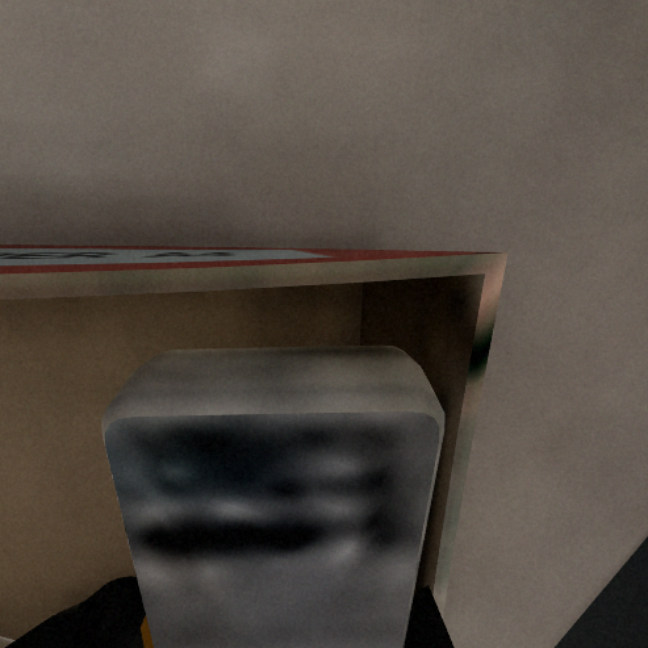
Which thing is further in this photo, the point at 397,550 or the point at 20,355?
the point at 20,355

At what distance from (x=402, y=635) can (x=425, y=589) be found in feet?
0.078

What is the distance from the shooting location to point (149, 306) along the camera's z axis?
0.426 feet

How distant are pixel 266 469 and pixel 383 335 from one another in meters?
0.077

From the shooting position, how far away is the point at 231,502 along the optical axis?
0.209 ft

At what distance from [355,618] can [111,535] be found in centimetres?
12.9

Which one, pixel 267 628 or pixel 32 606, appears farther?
pixel 32 606

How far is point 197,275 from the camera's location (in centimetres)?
6.6

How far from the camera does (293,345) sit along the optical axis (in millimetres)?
147

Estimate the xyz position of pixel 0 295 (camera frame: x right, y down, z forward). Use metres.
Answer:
(-0.048, -0.004, 0.060)

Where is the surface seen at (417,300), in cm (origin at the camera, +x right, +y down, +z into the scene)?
(2.4, -0.6, 10.8)

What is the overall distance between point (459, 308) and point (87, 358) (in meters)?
0.114

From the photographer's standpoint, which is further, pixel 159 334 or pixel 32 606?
pixel 32 606

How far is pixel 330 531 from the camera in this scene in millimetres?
67

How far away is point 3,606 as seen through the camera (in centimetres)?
16.7

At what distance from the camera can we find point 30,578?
0.539ft

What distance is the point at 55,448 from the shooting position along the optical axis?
14.3 centimetres

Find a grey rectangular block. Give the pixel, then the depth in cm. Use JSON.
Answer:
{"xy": [246, 597], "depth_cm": 7.3}
